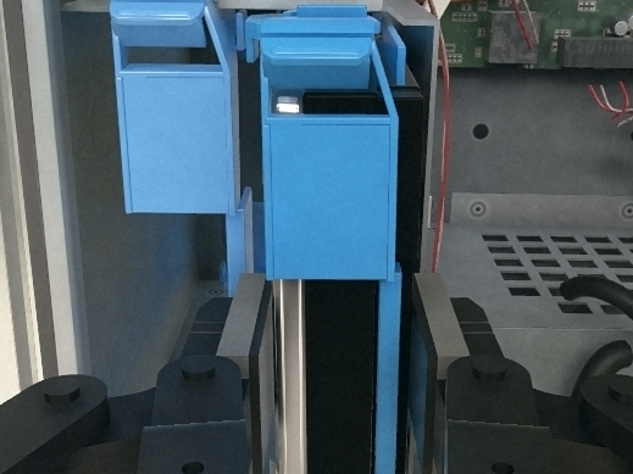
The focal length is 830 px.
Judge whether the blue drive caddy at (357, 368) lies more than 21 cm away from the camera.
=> no
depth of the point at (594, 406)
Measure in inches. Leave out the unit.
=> 4.4
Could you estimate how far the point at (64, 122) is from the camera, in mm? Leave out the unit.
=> 151
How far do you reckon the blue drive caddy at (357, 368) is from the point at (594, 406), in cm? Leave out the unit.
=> 4.4
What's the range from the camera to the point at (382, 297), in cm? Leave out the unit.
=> 13.8
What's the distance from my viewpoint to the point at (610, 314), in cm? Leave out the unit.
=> 24.2
